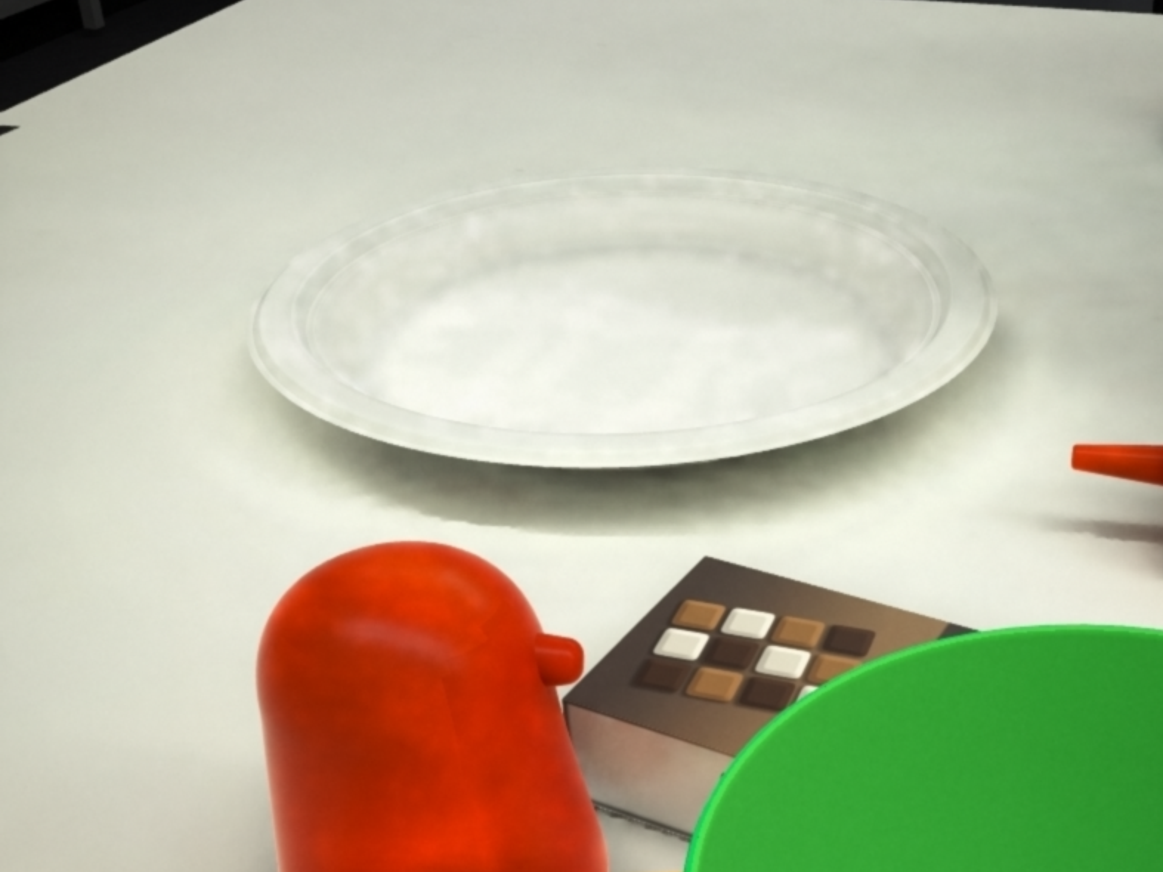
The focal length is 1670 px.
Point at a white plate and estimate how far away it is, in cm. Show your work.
Location: (546, 376)
Edge pixels: (247, 318), (995, 318)
Apparent size = 995 − 247 = 748 px
True size ≈ 17.4 cm
Depth = focal length × true size ÷ apparent size = 1670 × 17.4 ÷ 748 = 38.8 cm
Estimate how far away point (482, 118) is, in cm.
57.8
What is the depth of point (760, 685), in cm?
26.3
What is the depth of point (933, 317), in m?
0.397
